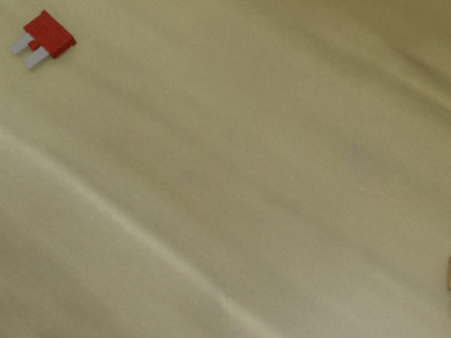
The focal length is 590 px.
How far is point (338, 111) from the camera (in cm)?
20.6
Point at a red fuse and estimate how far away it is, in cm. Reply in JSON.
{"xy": [57, 41], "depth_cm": 21.4}
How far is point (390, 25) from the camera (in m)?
0.22
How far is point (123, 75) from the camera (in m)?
0.21
